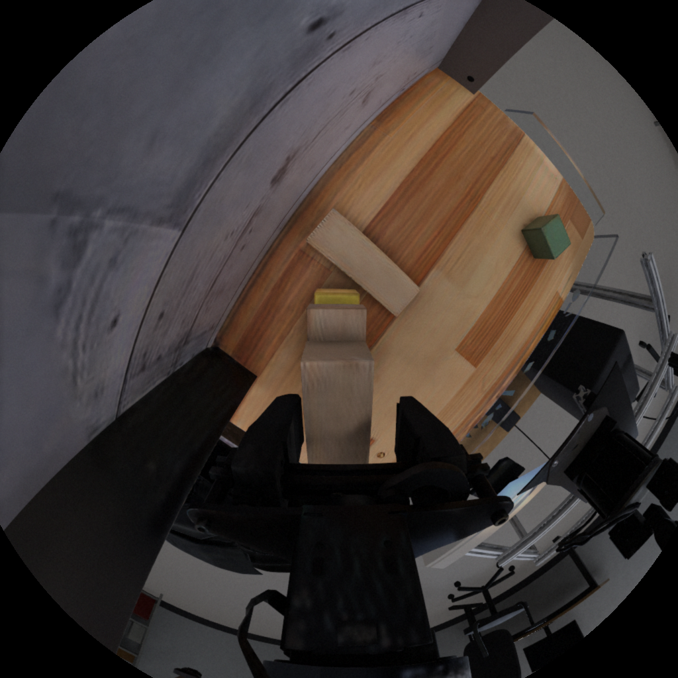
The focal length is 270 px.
How far do you reckon the green block at (x=536, y=234) is from the wooden plank at (x=322, y=322) in inches? A rough figure will do. Return JSON. Answer: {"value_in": 8}
How far do you reckon the point at (x=594, y=377) is from the natural wood arch block at (x=324, y=373) in inches? A rough figure will do. Return JSON. Answer: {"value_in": 20}
How far do you reckon the point at (x=444, y=313) is from the point at (x=600, y=360) in inches? A rough figure will do. Return JSON. Answer: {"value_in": 16}
How far do you reckon the point at (x=362, y=377) is from the point at (x=383, y=312) in inches? A rough figure will do. Return JSON. Answer: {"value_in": 4}
How far do you reckon the point at (x=426, y=165) is from the point at (x=530, y=222) in inches? A rough figure will do. Return JSON. Answer: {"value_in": 4}
Range to the natural wood arch block at (x=324, y=373) in inches? A rough figure will do. Return JSON. Answer: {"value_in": 4}
What's the camera's distance to the wooden plank at (x=322, y=322) in inches? A rough figure will do. Return JSON. Answer: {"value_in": 5}
which is nearer, the point at (x=383, y=312) or the point at (x=594, y=377)
Return JSON. Answer: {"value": "point at (x=383, y=312)"}
